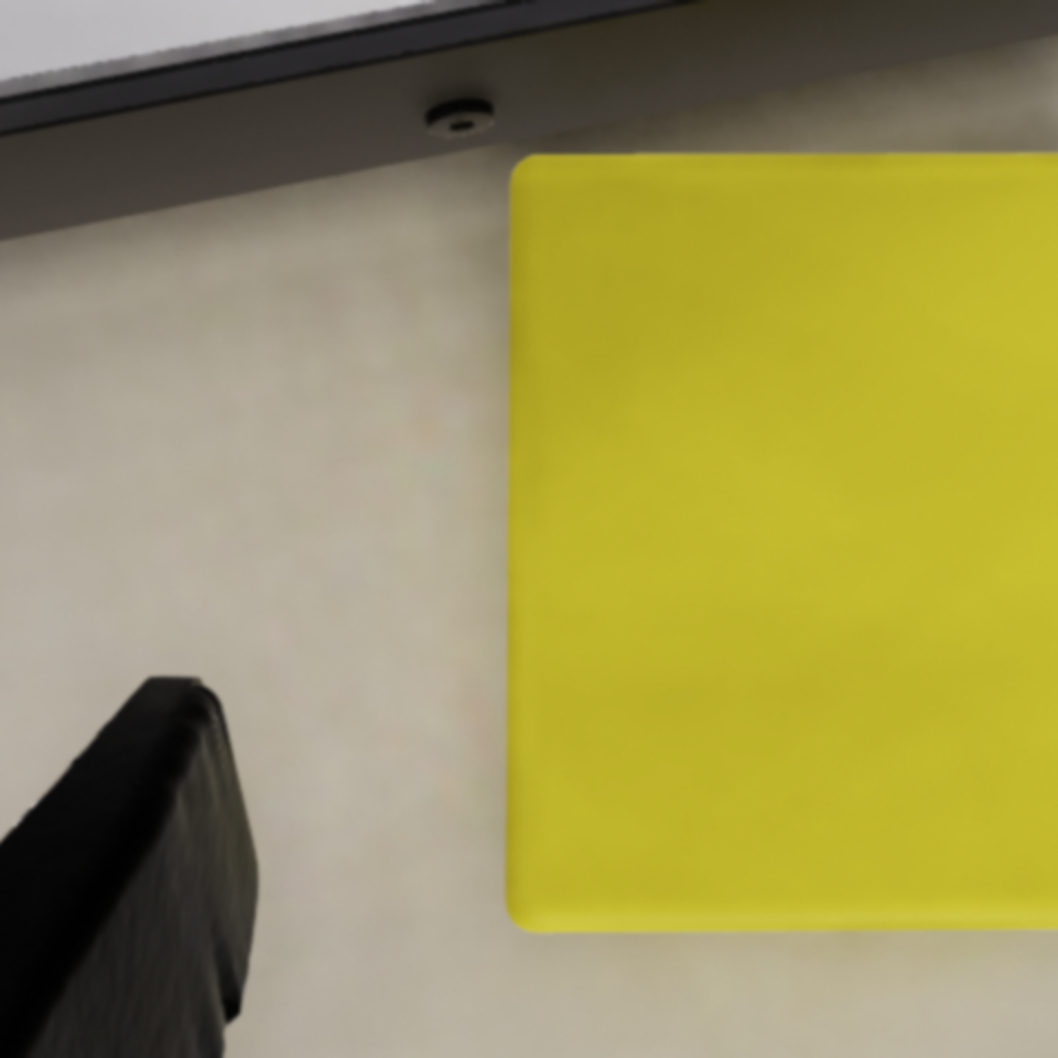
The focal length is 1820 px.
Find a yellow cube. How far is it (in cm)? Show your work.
Location: (818, 419)
Edge pixels: (899, 154), (902, 930)
Apparent size = √((902 − 899)² + (930 − 154)²) = 776 px
Actual size ≈ 6.0 cm
Depth = focal length × actual size ÷ apparent size = 1820 × 6.0 ÷ 776 = 14.1 cm
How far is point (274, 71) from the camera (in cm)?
16.4
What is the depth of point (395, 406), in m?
0.20
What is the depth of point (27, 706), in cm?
19.9
